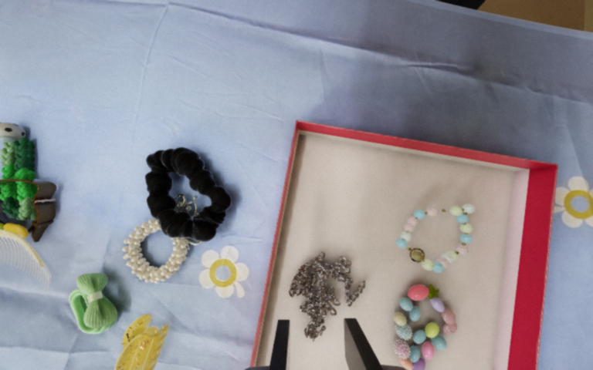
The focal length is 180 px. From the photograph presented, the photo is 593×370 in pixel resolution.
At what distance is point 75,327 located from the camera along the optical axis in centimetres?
17.1

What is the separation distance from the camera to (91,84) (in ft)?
0.59

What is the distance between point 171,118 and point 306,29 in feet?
0.53

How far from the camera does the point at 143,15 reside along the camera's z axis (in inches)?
7.15

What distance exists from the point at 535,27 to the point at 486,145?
0.14 m

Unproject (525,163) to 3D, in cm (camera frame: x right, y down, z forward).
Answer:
(18.8, -1.8, 15.1)

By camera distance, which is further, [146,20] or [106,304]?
[146,20]

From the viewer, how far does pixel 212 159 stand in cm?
18.0

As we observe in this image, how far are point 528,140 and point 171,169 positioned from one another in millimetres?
328

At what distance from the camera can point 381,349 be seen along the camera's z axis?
0.541 feet

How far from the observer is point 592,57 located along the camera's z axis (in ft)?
0.60

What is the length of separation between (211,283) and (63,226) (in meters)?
0.16

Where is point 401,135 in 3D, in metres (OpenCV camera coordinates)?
(0.100, -0.048, 0.177)

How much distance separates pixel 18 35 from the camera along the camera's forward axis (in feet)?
0.60

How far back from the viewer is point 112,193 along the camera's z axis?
181mm

